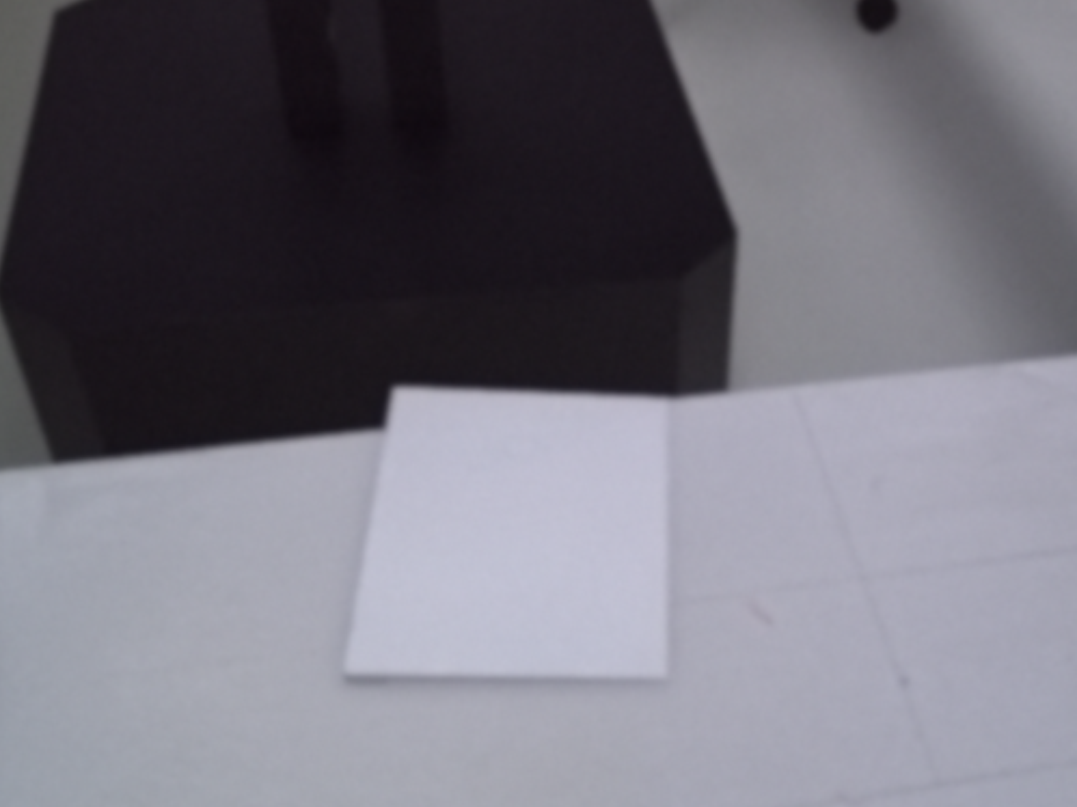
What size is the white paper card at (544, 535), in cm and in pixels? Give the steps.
Actual size ≈ 10.7 cm
Edge pixels: (367, 534), (666, 537)
Size in pixels = √((666 - 367)² + (537 - 534)²) = 299 px
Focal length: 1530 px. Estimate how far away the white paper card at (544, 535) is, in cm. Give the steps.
Depth = focal length × actual size / size in pixels = 1530 × 10.7 / 299 = 54.8 cm
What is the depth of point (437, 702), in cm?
49.6
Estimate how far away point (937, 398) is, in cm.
61.4
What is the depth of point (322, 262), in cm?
124.9
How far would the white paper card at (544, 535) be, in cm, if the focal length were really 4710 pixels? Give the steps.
Depth = focal length × actual size / size in pixels = 4710 × 10.7 / 299 = 168.6 cm
